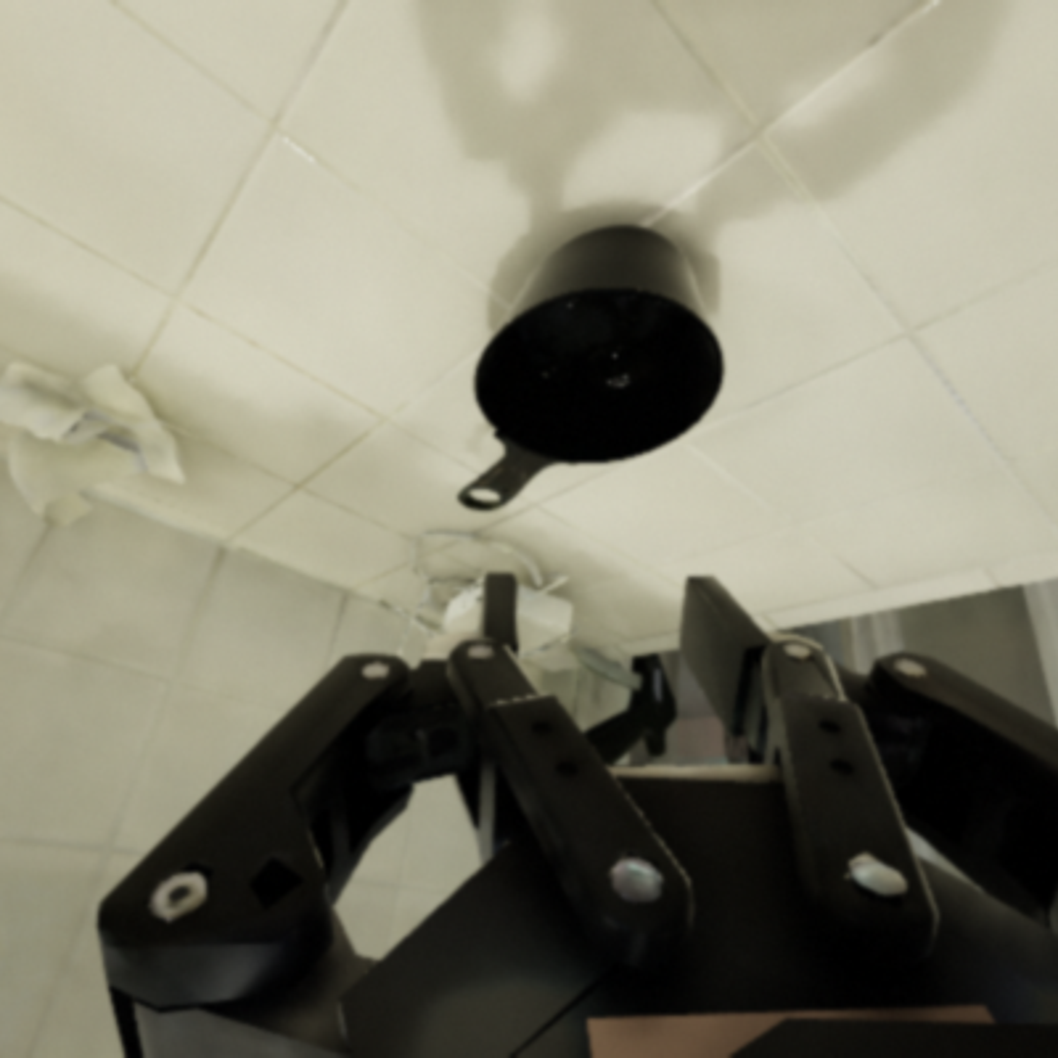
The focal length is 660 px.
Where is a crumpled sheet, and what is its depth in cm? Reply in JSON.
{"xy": [112, 421], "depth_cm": 38.3}
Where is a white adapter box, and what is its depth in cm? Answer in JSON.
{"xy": [456, 612], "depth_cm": 52.2}
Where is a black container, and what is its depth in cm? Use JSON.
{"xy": [559, 350], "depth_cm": 28.3}
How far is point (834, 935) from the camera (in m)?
0.067
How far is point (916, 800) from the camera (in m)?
0.119
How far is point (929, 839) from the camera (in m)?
0.114
